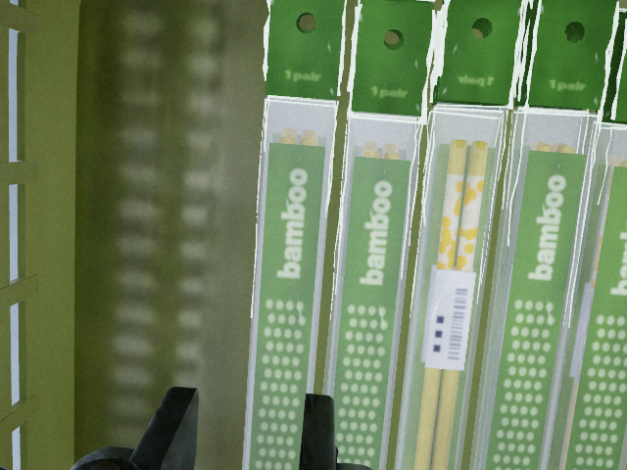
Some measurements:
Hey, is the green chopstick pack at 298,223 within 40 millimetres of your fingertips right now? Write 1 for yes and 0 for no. 0
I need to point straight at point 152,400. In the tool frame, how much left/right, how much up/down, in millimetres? left by 52 millimetres and down by 42 millimetres
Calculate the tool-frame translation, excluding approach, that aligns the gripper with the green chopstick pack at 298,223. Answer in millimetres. right by 8 millimetres and up by 34 millimetres
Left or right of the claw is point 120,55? left
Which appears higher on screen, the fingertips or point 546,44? point 546,44
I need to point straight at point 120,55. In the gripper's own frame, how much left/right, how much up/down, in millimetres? left by 57 millimetres and up by 91 millimetres
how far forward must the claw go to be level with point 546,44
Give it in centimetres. 8.5 centimetres
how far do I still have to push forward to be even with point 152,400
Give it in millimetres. 106 millimetres
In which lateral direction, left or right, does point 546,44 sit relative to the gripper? right
